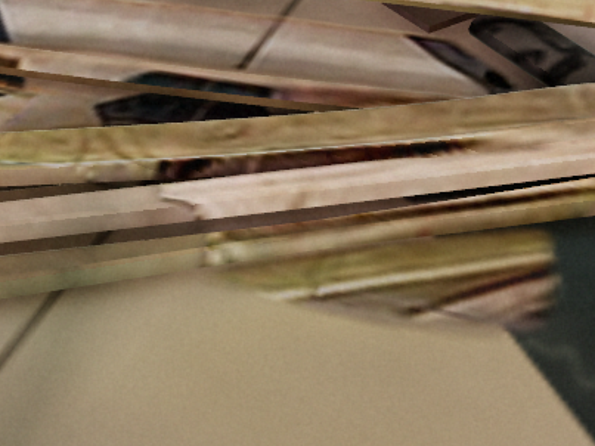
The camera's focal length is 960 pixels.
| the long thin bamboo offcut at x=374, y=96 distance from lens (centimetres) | 31.2 |
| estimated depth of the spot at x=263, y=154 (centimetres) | 28.6 |
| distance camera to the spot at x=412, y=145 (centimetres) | 28.3 |
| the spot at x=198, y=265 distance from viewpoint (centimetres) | 26.9 |
